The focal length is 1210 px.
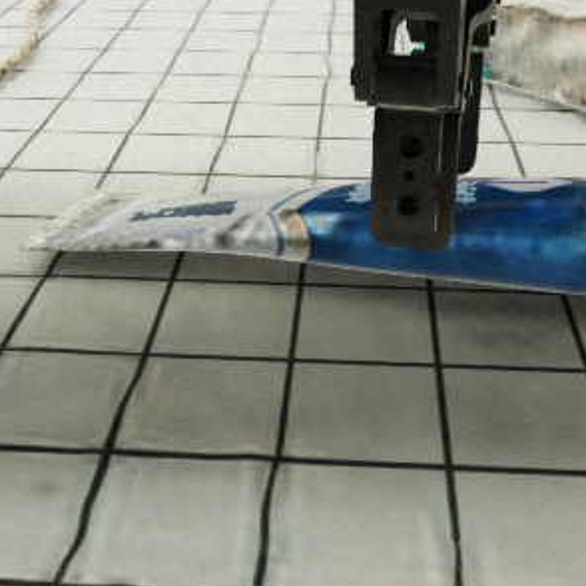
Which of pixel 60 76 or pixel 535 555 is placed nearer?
pixel 535 555

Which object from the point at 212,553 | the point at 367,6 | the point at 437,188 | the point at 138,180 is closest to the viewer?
the point at 212,553

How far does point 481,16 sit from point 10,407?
0.493ft

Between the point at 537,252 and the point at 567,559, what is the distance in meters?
0.113

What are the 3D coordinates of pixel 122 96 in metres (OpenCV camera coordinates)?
(-0.077, -0.089, 0.545)

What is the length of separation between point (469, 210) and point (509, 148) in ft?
0.490

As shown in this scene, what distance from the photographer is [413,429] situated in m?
0.285

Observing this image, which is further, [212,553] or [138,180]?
[138,180]

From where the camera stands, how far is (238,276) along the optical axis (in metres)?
0.365

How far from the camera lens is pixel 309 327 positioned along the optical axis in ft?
1.094

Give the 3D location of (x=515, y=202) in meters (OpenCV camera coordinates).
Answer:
(0.062, -0.025, 0.338)

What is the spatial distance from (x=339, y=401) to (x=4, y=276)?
123mm

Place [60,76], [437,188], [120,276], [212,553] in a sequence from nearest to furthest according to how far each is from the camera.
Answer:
[212,553] < [437,188] < [120,276] < [60,76]

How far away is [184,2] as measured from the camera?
739mm

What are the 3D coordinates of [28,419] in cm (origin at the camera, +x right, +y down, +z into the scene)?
(-6.3, 3.0, 28.7)

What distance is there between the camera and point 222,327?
333 millimetres

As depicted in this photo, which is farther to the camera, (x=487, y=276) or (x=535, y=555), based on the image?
(x=487, y=276)

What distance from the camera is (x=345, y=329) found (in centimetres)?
33.2

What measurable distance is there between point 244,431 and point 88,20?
1.513 feet

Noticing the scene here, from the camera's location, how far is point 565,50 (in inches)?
20.48

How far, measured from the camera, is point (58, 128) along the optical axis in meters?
0.500

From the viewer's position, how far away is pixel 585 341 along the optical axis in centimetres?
32.7
